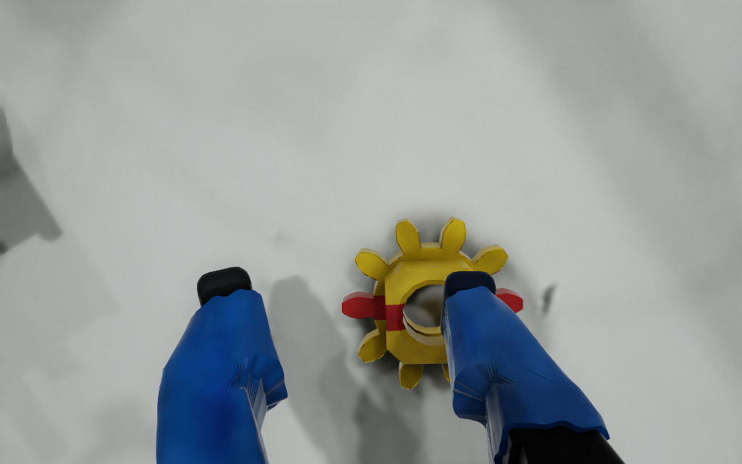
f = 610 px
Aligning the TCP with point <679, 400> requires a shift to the right.
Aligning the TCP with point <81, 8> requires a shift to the left.
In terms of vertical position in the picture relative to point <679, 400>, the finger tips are further up.
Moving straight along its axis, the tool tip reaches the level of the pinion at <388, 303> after 1.3 cm.
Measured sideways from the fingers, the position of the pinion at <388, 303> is 0.2 cm to the right.
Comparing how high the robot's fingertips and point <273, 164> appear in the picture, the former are lower.
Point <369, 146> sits 4.9 cm from the gripper's fingertips.
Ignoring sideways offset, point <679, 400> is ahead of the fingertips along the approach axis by 1.1 cm.
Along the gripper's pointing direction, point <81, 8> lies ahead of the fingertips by 6.8 cm.
